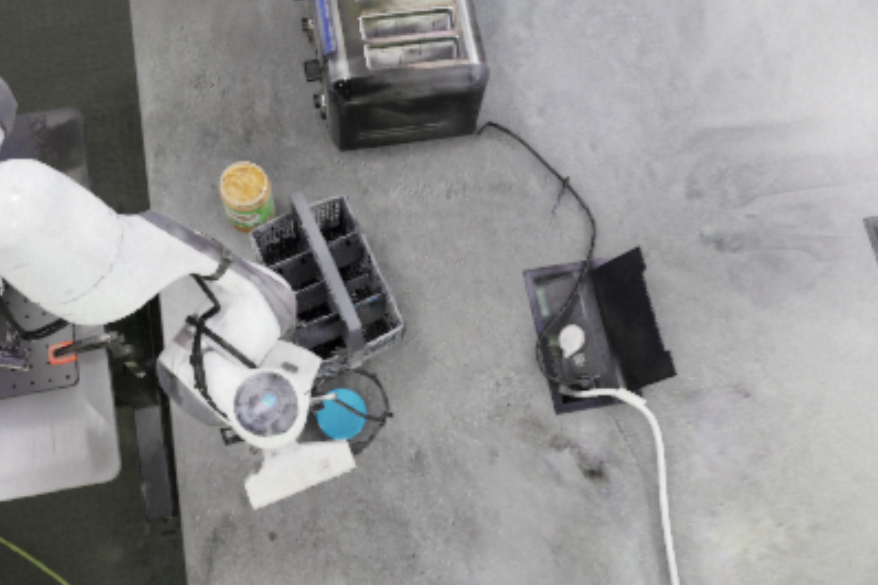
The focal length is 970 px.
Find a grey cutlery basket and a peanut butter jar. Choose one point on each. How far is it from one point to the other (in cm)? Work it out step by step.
Grey cutlery basket: at (345, 248), depth ≈ 142.1 cm
Peanut butter jar: at (257, 206), depth ≈ 141.5 cm
Difference across the image ≈ 14.2 cm
Depth difference = 142.1 − 141.5 = 0.6 cm
Total distance = √(difference across the image² + depth difference²) = √(14.2² + 0.6²) = 14.2 cm
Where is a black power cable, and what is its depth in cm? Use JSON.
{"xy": [585, 378], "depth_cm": 145.5}
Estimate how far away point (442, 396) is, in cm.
144.0
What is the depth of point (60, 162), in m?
1.532
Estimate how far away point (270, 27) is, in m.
1.632
